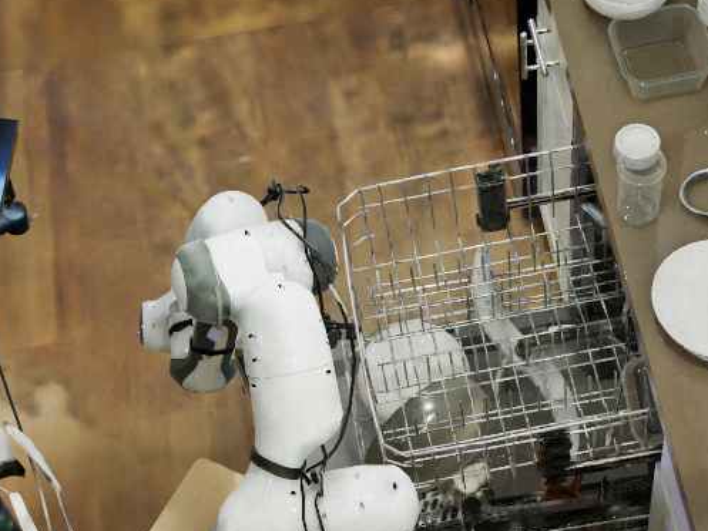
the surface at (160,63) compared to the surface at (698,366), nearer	The surface at (698,366).
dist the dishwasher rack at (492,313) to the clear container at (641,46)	0.5 m.
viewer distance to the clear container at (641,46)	2.6 m.
